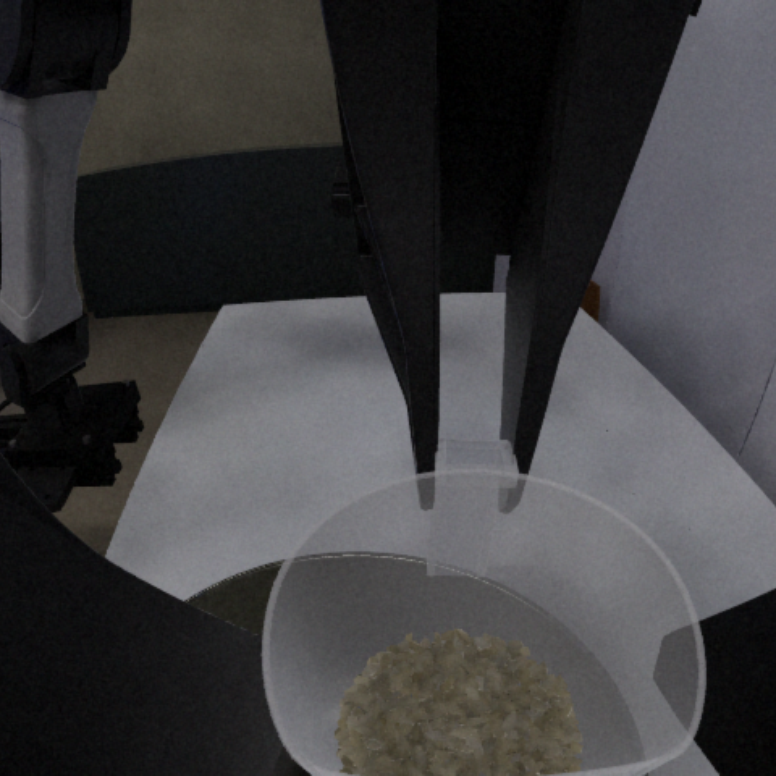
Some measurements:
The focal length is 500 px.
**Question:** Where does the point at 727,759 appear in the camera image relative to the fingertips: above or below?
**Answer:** Below.

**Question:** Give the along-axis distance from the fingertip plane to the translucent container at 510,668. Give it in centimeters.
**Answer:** ~2.2 cm.

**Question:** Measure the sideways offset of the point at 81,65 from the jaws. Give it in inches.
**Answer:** 9.1 in left.

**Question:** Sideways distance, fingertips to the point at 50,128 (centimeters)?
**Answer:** 25.1 cm left.

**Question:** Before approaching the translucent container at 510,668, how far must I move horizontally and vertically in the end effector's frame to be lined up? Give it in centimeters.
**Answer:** 1.0 cm right, then 1.6 cm down.

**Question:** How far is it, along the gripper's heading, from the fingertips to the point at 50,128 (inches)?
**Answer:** ~6.8 in.

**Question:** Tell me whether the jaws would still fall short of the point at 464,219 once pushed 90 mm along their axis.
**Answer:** No.

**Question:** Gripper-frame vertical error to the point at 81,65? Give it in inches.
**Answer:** 9.7 in up.

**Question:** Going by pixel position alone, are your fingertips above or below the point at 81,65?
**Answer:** Below.

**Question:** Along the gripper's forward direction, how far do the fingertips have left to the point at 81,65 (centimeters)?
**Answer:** ~17.0 cm.

